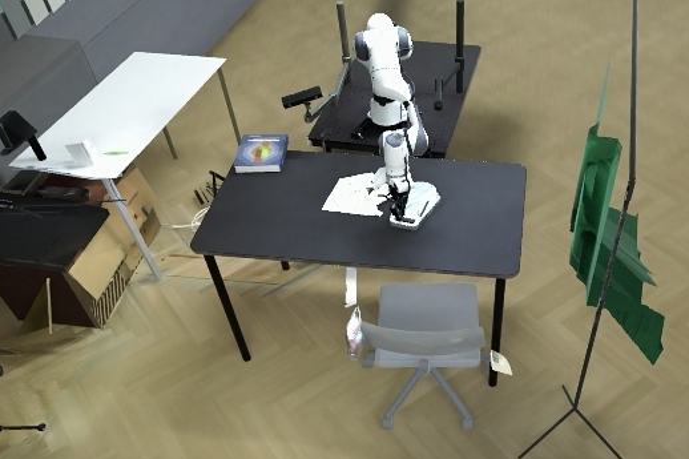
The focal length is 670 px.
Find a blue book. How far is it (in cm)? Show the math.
Location: (258, 157)
Edge pixels: (236, 154), (285, 154)
Apparent size = 285 - 236 = 49 px
Physical size ~ 22.1 cm
Distance = focal length * physical size / apparent size = 670 * 22.1 / 49 = 302.2 cm
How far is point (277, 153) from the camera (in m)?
2.968
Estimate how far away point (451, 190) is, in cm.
281.4
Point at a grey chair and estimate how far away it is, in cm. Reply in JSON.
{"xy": [470, 338], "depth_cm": 234.6}
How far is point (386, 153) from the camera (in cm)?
238.1
